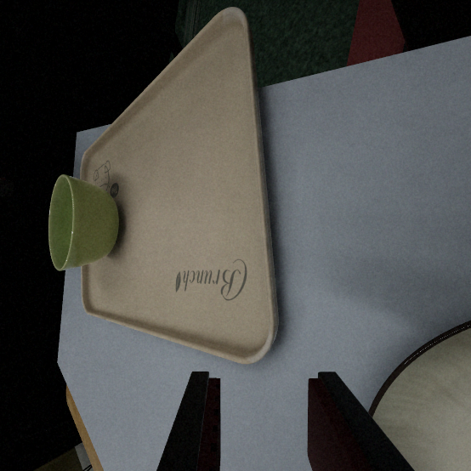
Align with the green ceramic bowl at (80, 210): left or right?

left

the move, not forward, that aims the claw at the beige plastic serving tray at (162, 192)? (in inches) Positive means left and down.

3.2, -3.1

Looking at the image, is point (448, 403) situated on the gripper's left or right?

right

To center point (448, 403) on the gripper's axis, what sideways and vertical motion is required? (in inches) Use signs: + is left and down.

-3.0, 0.8

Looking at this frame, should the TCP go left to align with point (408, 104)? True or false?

False

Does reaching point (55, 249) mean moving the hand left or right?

left

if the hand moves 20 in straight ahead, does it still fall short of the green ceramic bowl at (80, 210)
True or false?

False

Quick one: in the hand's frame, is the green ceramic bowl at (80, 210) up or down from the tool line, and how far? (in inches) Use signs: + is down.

-2.4

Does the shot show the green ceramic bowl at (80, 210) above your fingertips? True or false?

True

